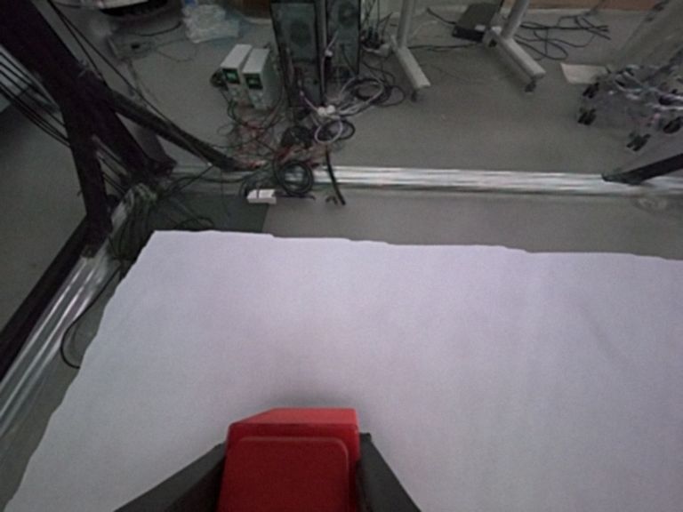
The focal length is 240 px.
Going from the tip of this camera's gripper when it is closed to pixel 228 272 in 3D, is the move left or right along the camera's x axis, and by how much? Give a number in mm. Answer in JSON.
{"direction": "left", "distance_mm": 52}

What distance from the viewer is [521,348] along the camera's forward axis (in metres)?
0.115

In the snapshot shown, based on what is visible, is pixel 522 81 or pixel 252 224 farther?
pixel 522 81

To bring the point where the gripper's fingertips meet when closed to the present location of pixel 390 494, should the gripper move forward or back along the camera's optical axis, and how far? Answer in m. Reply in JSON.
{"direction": "back", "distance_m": 0.026}

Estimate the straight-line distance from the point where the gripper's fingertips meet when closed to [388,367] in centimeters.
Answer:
5.5

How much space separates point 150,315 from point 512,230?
1024 millimetres

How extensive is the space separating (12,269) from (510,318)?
51.25 inches

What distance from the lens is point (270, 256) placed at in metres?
0.136

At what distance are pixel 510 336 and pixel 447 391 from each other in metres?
0.044

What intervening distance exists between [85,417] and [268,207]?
0.830 metres

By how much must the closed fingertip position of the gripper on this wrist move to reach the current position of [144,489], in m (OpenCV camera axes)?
(-0.064, 0.033, 0.023)

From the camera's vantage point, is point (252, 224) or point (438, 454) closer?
point (438, 454)

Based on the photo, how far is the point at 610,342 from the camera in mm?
117

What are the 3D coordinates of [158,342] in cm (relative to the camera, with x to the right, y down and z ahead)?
(-8.8, 4.2, 11.4)

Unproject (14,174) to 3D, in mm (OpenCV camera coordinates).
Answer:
(-1297, -323, 937)

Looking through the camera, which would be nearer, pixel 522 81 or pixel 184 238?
pixel 184 238

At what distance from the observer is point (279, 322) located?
4.69 inches

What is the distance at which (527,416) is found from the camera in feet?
0.336

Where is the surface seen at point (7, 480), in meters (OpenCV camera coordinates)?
(-0.746, 0.501, 0.528)

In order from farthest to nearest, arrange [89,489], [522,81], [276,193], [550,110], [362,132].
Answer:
[522,81], [550,110], [362,132], [276,193], [89,489]

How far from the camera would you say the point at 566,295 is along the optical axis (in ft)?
0.418

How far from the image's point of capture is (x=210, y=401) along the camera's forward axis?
0.103m

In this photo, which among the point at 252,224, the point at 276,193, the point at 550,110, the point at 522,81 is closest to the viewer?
the point at 252,224

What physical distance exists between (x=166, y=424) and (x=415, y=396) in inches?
4.22

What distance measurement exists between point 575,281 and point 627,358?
40mm

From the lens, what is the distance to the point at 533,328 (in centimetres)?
11.9

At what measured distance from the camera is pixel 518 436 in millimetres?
99
